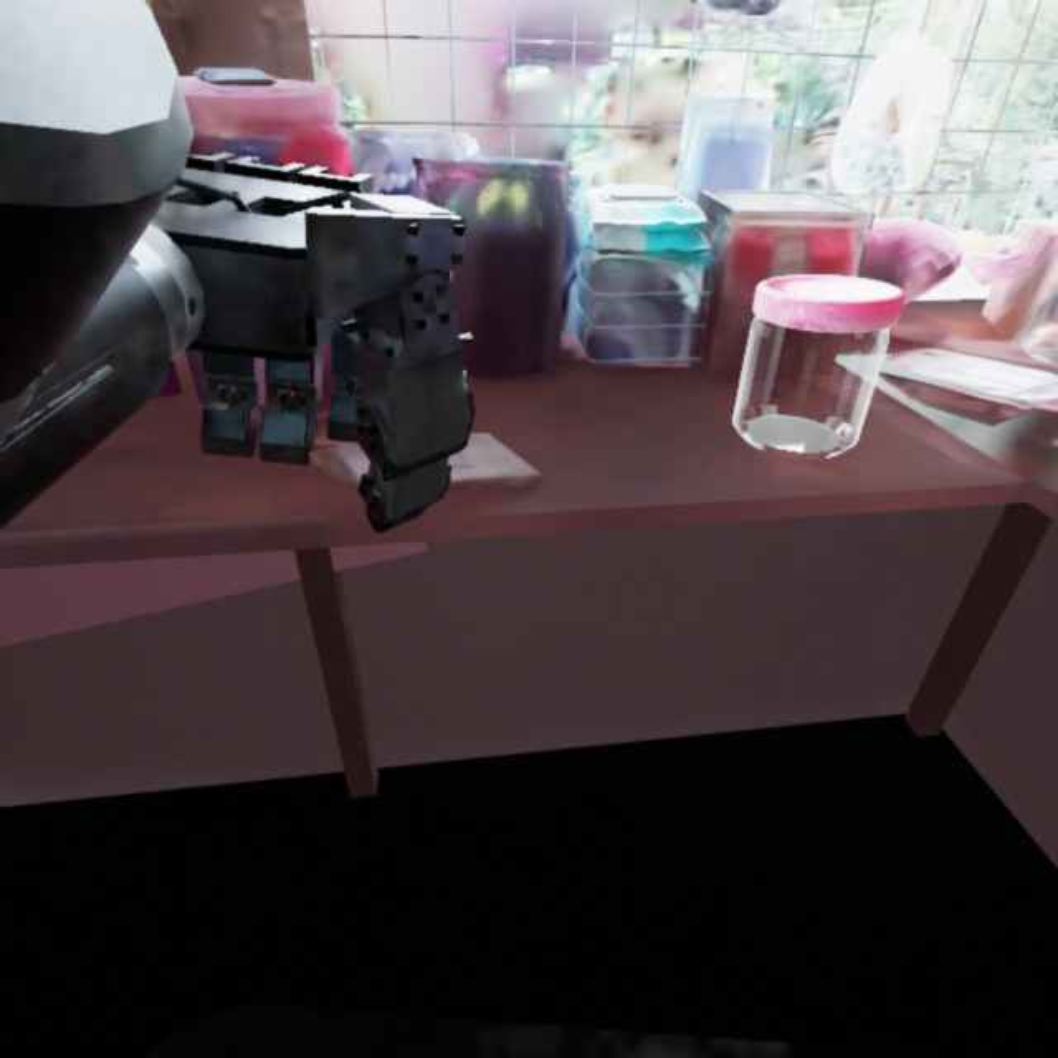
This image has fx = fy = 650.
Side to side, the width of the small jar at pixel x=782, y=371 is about 78 millimetres.
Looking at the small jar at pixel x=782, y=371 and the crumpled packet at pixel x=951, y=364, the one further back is the crumpled packet.
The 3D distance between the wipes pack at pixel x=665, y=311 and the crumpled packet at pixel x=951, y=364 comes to 237 millimetres.
